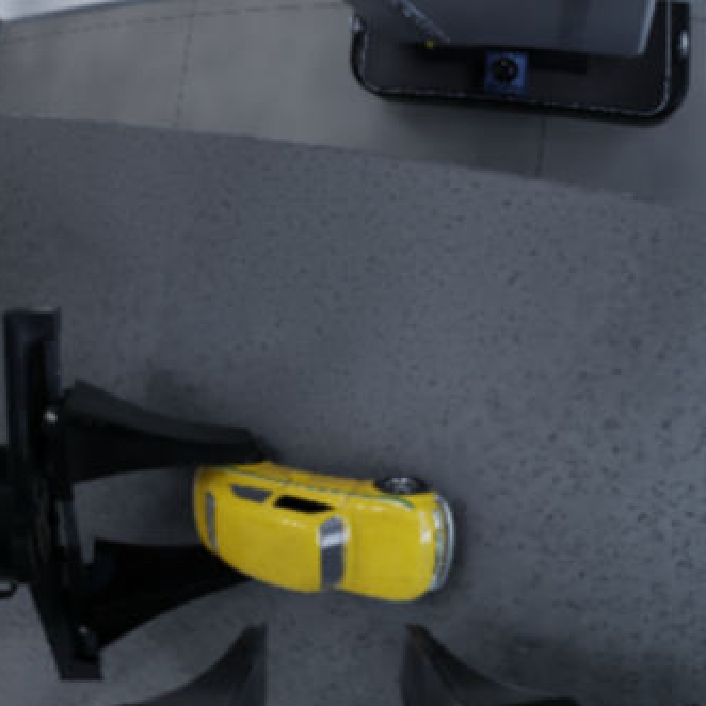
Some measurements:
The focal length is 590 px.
Q: By what amount is the yellow toy car at (316, 517) deeper than pixel (448, 655)?
1: 90mm
2: 55mm
A: 2
Q: What depth would a depth sensor at the camera report for pixel (143, 62)?
1: 204mm
2: 1232mm
3: 372mm
4: 677mm
A: 2
Q: Let me know the depth of pixel (278, 414).
1: 234mm
2: 628mm
3: 383mm
A: 1
Q: Length of the straight line joining pixel (295, 457) and the yellow toy car at (316, 517)?
1: 43mm
2: 300mm
3: 83mm
4: 157mm
A: 1
Q: Give me the direct distance from pixel (26, 278) to pixel (278, 414).
1: 116mm
2: 81mm
3: 167mm
4: 56mm
A: 3
Q: I want the one farther from the camera, pixel (26, 278) or pixel (227, 532).
1: pixel (26, 278)
2: pixel (227, 532)
A: 1
Q: how far away is pixel (677, 451) from the camera in this shot
1: 271mm
2: 413mm
3: 178mm
4: 117mm
A: 3
